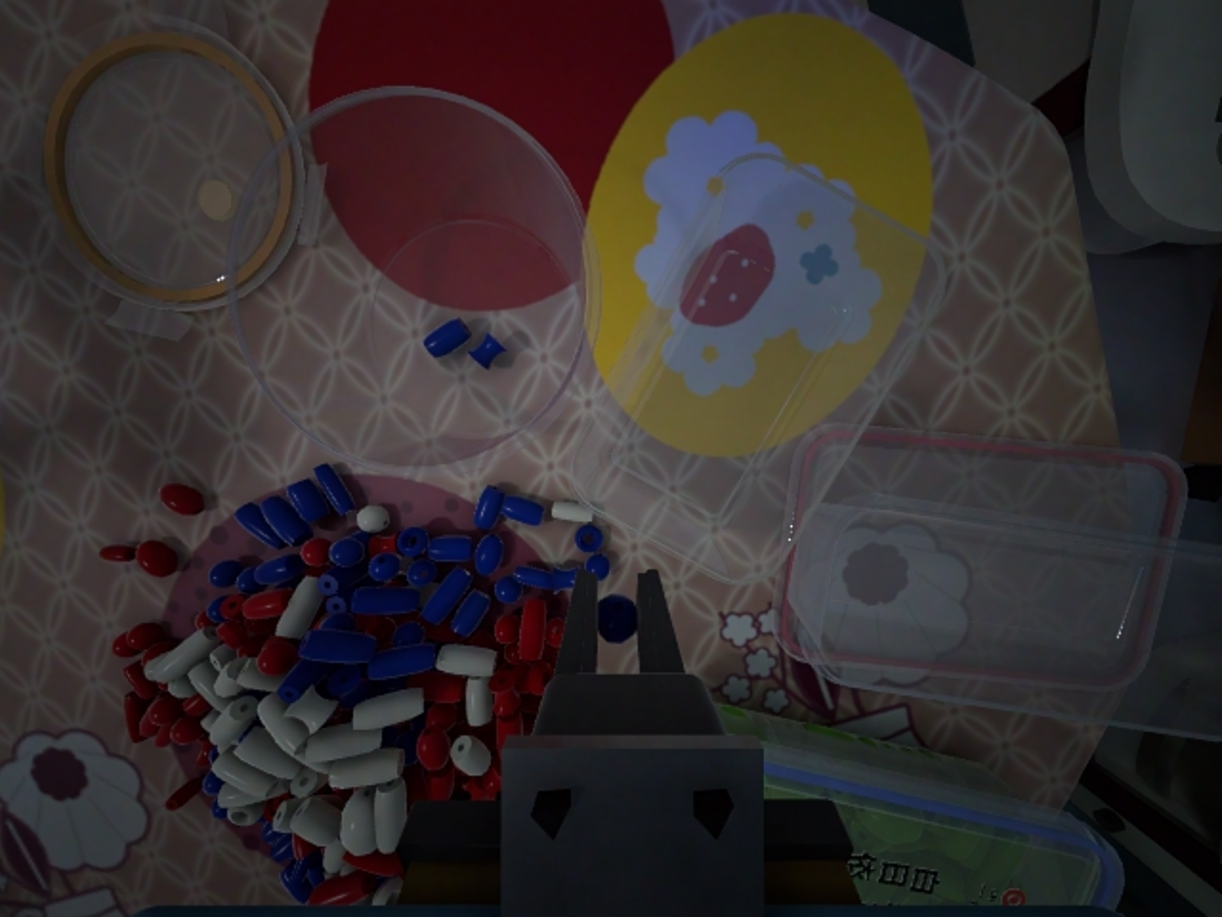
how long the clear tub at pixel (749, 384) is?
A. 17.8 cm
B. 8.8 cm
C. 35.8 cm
A
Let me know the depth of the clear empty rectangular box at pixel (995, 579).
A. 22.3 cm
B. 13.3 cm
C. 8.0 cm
A
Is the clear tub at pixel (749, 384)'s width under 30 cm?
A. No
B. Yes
B
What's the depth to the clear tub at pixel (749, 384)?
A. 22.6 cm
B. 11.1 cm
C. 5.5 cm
A
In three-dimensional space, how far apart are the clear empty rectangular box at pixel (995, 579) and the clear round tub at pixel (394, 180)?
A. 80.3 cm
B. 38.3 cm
B
